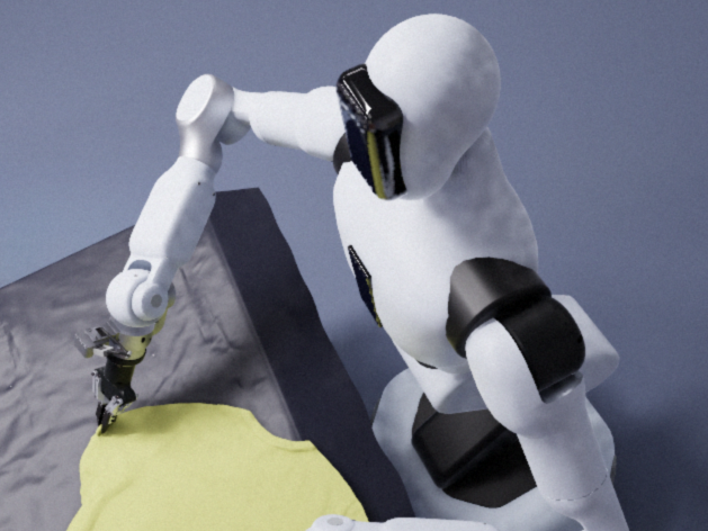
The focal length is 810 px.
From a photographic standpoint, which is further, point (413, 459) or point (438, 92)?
point (413, 459)

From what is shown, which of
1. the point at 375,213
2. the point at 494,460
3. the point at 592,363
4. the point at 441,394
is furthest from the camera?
the point at 494,460

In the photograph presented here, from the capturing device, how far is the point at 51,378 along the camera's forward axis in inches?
61.06

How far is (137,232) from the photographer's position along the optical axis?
133.7cm

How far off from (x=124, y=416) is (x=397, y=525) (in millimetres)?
623

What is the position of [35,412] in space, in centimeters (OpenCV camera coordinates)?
(-59.7, 27.5, 151.8)

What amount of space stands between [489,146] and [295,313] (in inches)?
30.28

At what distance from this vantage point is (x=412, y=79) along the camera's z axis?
0.783 metres

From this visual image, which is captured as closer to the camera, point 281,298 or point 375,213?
point 375,213

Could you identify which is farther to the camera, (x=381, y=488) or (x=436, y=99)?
(x=381, y=488)

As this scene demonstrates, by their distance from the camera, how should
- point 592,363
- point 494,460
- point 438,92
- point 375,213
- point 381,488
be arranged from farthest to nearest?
point 494,460, point 592,363, point 381,488, point 375,213, point 438,92

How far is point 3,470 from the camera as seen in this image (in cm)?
146.6

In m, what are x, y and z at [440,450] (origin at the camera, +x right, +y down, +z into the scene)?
(0.185, 0.395, 1.746)

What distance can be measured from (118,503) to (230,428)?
8.89 inches

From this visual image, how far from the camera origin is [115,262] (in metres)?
1.672

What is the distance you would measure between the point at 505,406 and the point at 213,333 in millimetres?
770

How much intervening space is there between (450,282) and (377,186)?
0.160m

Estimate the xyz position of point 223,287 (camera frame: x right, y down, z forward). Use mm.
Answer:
(-259, 43, 1604)

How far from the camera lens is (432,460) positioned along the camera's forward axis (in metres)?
1.756

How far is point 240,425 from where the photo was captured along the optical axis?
1445 mm

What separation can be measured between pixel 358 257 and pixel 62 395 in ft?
2.550

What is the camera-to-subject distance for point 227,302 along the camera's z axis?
1.585m

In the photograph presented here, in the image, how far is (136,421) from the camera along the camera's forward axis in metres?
1.476
